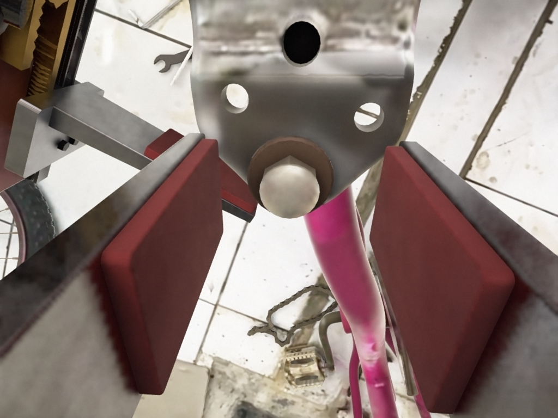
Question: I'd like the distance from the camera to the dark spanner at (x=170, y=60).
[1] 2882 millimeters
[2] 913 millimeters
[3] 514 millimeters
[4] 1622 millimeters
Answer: [3]

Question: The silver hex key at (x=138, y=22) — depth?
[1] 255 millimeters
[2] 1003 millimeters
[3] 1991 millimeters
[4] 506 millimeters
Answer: [4]

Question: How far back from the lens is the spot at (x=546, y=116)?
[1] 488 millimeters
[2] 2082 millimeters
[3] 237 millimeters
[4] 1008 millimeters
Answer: [1]

